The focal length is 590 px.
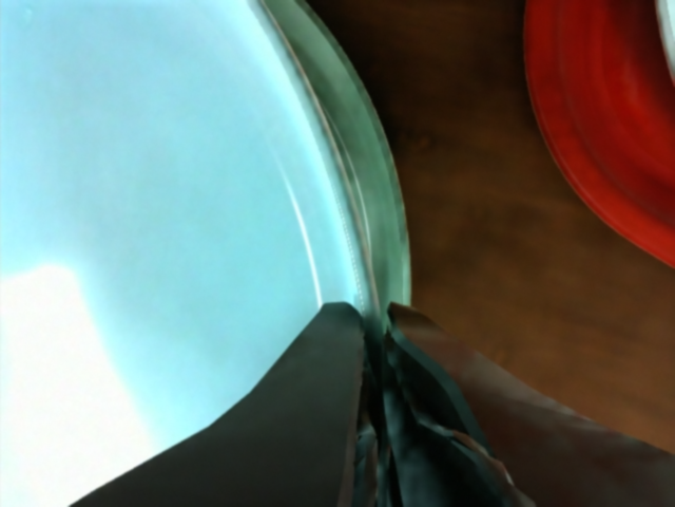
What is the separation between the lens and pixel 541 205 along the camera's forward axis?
13.4cm

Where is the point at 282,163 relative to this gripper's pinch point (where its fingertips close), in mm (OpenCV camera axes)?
(-12, -25, 10)

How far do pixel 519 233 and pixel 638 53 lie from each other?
0.147 feet

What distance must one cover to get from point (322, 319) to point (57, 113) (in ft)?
0.22

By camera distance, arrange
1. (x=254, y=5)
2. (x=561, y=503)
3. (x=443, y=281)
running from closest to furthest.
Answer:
(x=561, y=503) → (x=254, y=5) → (x=443, y=281)

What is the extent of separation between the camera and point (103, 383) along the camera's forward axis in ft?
0.32

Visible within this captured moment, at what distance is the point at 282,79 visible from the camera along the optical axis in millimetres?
75

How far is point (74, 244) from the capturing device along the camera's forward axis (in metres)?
0.10

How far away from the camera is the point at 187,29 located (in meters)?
0.09

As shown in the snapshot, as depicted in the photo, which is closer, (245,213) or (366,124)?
(245,213)

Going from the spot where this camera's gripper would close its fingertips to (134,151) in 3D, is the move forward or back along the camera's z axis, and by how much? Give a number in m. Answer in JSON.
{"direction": "forward", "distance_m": 0.020}

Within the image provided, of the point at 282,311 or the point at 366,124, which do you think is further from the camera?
the point at 366,124

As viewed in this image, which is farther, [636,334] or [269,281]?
[636,334]

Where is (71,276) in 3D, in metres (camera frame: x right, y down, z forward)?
(-0.046, 0.004, 0.101)

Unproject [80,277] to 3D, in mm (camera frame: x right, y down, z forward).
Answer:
(-44, 4, 100)

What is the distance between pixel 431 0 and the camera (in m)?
0.14

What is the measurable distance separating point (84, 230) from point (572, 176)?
90 millimetres

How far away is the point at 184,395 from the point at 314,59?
0.09m

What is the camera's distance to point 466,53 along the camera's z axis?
138mm

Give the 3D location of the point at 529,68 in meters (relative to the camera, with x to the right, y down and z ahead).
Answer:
(0.038, -0.037, 0.116)

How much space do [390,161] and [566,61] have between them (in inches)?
1.59

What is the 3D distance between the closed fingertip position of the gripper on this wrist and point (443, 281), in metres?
0.07

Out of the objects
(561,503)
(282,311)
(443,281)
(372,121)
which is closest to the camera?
(561,503)

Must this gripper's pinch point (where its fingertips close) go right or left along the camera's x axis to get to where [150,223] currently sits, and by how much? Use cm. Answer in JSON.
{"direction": "left", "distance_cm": 3.4}

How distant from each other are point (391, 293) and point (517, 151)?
0.04 metres

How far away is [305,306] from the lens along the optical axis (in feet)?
0.28

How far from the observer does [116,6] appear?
0.10 metres
